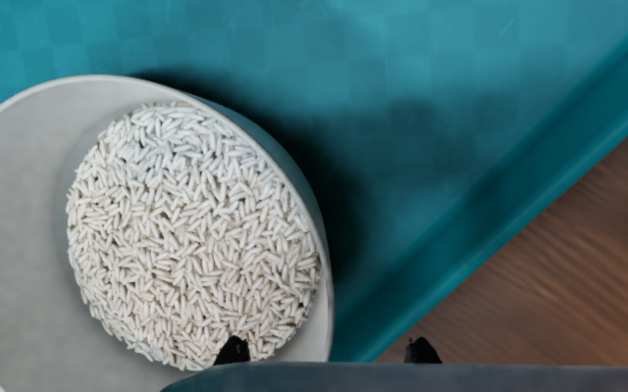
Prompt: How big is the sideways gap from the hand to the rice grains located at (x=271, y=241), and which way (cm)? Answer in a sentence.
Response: It's 1.6 centimetres left.

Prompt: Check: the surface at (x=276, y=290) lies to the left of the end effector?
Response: Yes

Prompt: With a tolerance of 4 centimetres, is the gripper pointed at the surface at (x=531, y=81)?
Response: No

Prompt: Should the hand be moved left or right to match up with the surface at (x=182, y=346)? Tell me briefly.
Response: Hmm, left.

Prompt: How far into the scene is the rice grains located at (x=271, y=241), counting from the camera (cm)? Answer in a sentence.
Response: The rice grains located at (x=271, y=241) sit about 18.2 centimetres away.

